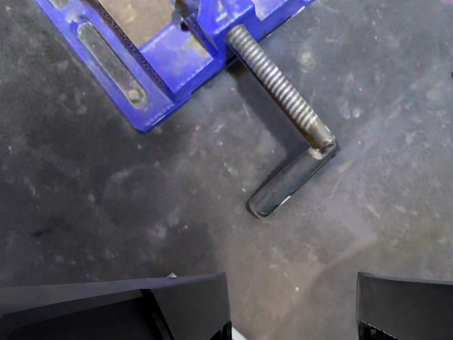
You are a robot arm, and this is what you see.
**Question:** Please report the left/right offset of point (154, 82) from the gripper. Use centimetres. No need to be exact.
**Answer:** 7 cm to the left, roughly.

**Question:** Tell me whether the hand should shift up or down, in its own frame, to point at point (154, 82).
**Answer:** Go up.

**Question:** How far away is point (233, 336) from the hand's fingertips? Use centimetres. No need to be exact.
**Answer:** About 15 cm from point (233, 336).

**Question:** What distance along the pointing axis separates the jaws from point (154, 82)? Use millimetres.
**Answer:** Approximately 168 mm.

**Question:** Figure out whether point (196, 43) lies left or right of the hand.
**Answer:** It's left for point (196, 43).

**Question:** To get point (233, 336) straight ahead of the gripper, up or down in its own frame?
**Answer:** The gripper should go down.

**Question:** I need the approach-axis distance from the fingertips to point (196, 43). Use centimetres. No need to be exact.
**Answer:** 15 cm in the pointing direction.

